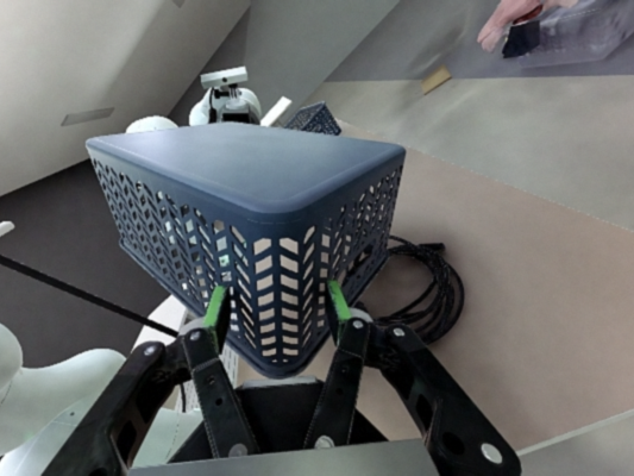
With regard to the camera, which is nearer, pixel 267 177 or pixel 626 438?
pixel 267 177

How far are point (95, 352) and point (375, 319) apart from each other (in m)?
0.556

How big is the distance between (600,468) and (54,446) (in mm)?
1292

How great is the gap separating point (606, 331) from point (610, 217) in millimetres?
1229

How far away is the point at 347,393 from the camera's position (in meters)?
0.085

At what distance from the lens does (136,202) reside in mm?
193

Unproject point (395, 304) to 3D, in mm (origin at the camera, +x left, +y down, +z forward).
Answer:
(-112, 98, 370)

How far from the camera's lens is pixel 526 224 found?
0.330 meters

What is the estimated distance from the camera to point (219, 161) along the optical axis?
17.3 centimetres

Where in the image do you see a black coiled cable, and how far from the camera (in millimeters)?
(427, 336), 306 millimeters

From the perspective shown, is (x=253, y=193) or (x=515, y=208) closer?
(x=253, y=193)

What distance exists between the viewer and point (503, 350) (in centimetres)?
26.7

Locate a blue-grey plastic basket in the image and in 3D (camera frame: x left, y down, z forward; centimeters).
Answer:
(200, 166), at (8.6, -5.3, 16.1)

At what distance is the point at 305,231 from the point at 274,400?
74mm

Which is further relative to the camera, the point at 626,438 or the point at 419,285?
the point at 626,438

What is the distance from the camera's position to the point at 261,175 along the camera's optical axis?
0.150 meters

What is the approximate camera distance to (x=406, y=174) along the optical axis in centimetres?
54.0

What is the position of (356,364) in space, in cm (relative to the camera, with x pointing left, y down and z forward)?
(-1.4, 5.0, 9.5)

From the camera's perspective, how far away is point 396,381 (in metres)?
0.119
